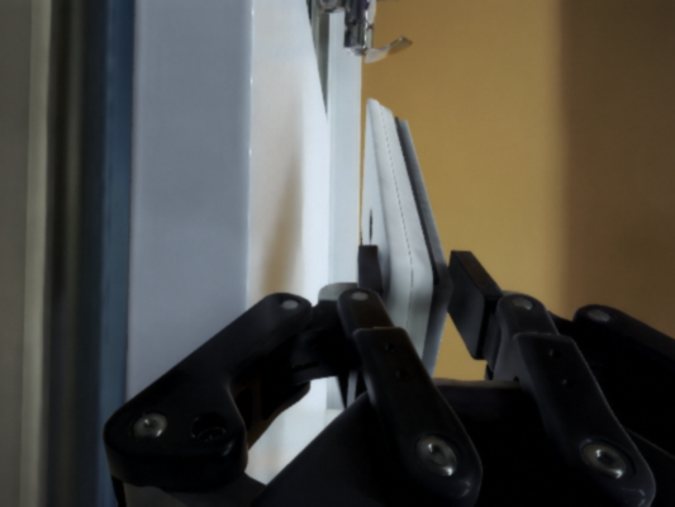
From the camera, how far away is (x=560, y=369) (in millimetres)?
90

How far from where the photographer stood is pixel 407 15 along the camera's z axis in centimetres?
79.7

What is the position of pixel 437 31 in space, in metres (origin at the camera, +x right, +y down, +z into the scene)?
(0.171, -0.380, 0.795)

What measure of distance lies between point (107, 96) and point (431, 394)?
7.98 inches

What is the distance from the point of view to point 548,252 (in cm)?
78.4

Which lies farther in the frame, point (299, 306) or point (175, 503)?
point (299, 306)

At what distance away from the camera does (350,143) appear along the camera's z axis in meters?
0.773

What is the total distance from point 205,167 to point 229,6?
6.2 centimetres

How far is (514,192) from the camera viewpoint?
2.583ft

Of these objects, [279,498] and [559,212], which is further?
[559,212]

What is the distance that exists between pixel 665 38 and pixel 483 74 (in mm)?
305

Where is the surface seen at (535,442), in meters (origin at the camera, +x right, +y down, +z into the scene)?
(0.034, 0.033, 0.080)

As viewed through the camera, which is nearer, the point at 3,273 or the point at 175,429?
the point at 175,429

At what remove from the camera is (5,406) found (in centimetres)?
18.8

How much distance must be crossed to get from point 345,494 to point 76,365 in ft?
0.609

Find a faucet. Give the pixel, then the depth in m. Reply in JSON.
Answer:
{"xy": [360, 44], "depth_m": 0.655}

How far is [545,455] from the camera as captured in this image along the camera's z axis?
0.251 feet

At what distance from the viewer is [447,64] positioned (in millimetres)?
794
